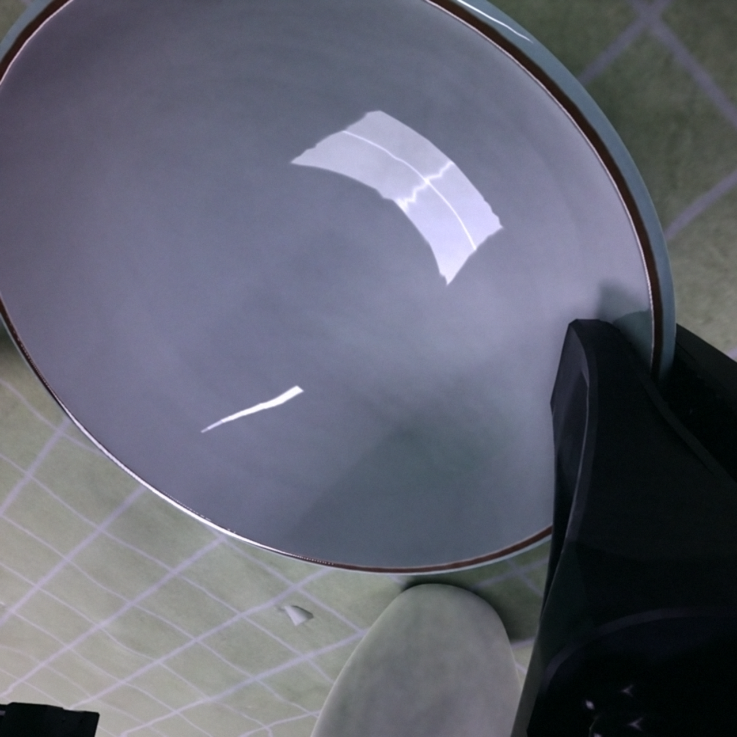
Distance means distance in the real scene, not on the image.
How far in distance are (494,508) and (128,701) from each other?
1.264ft

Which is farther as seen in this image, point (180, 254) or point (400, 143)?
point (180, 254)

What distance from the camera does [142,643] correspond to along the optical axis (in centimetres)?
37.5

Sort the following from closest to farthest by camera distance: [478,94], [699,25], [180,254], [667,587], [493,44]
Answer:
[667,587], [493,44], [478,94], [699,25], [180,254]

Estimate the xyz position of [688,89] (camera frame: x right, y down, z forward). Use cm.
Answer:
(6.5, -5.7, 14.0)

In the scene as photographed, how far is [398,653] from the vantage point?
0.234 meters

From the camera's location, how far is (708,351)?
104mm

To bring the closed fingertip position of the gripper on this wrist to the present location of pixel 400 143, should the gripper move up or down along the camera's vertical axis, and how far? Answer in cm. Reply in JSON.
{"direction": "up", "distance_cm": 4.1}

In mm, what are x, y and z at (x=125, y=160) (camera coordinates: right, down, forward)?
(-49, -42, 139)

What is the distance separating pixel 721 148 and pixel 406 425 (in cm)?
9.1

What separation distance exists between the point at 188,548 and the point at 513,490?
0.201 m

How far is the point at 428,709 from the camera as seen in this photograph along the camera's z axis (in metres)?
0.215

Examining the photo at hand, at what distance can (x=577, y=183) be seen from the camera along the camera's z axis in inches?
4.39

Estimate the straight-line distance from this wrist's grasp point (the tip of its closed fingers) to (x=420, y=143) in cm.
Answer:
5.3

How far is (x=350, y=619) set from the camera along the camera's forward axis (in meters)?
0.306

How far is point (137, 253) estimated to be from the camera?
0.154 m

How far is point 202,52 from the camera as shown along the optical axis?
0.121m

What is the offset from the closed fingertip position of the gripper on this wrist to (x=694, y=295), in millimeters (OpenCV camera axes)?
(35, -16, 41)

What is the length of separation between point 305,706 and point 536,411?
0.298m

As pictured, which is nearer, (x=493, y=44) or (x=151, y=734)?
(x=493, y=44)

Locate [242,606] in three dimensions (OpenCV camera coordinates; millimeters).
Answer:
(-59, 111, 323)

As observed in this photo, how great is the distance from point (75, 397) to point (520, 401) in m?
0.097

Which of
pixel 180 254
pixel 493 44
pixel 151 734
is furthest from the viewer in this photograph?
pixel 151 734

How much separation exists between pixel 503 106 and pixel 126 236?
8.6 cm

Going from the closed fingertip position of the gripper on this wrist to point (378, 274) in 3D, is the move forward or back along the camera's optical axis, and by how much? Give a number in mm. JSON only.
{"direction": "forward", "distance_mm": 28}

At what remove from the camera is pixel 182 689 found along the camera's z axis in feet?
1.318

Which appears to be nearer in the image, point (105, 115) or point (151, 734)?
point (105, 115)
